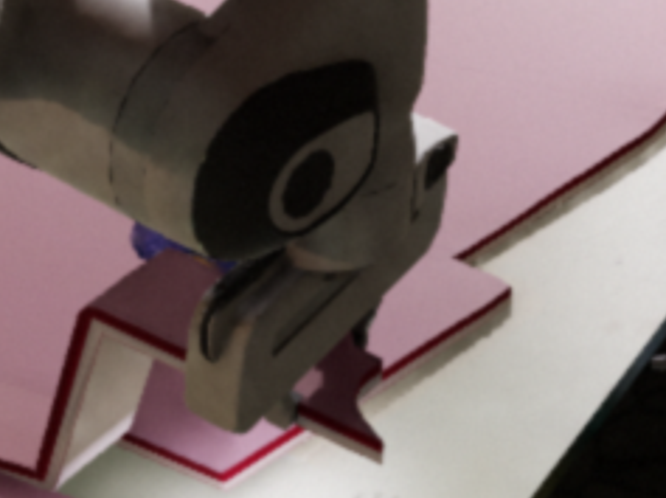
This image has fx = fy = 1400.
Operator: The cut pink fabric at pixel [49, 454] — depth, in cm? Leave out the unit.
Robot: 95.0
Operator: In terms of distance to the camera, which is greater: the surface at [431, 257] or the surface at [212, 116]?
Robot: surface at [431, 257]
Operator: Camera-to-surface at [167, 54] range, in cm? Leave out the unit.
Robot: 58.1
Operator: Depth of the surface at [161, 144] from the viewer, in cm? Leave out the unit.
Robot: 57.1
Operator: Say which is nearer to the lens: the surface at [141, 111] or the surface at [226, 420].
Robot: surface at [141, 111]
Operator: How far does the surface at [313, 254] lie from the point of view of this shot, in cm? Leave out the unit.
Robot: 69.2
